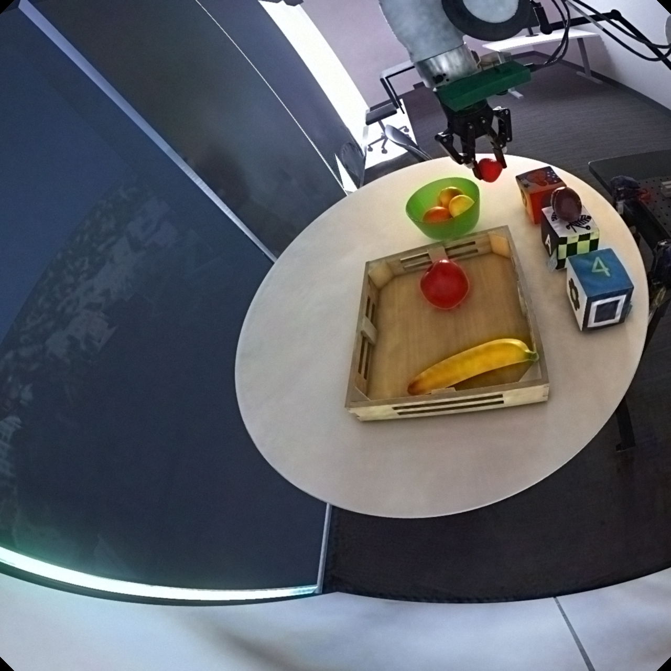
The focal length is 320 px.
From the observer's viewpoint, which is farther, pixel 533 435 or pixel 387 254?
pixel 387 254

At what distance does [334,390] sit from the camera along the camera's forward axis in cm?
55.3

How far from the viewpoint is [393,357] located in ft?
1.70

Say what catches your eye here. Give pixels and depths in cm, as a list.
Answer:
- large red apple (440,287): 46.7 cm
- banana (488,355): 39.1 cm
- chair (391,135): 127.7 cm
- blue topped block (608,295): 29.9 cm
- dark purple plum (565,201): 35.2 cm

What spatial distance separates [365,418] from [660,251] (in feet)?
2.09

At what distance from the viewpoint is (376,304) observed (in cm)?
60.4

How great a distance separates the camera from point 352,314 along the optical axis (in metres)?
0.64

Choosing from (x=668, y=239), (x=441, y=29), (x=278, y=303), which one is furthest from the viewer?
(x=278, y=303)

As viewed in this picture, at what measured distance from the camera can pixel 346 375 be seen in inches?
21.98

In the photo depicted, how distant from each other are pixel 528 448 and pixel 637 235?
0.66 metres

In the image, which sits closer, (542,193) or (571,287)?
(571,287)

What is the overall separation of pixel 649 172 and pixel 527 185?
0.48 metres

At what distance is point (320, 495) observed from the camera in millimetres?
451

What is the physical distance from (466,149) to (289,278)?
0.55 meters

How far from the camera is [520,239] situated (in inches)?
20.11

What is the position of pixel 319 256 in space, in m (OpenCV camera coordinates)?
(-0.042, -0.207, 0.824)

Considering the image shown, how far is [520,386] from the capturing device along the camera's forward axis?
1.098ft

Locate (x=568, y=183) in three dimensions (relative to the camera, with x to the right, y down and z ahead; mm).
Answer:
(505, -329, 510)
